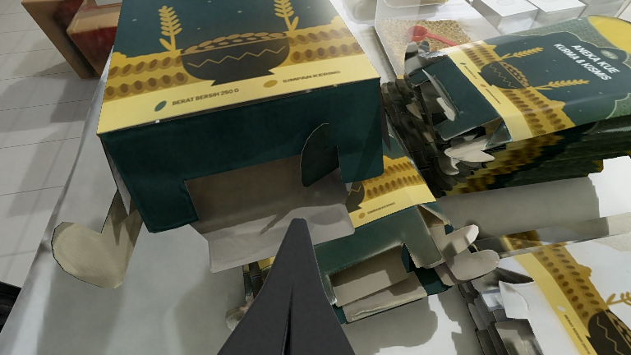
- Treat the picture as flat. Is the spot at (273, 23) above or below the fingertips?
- above
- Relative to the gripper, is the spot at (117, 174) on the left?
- yes
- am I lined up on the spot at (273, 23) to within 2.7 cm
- no
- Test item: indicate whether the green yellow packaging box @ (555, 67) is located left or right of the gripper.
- right
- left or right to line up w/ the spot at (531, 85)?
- right
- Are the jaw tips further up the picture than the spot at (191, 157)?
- no
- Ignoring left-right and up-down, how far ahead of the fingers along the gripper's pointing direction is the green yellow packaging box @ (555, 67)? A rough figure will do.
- 20 cm
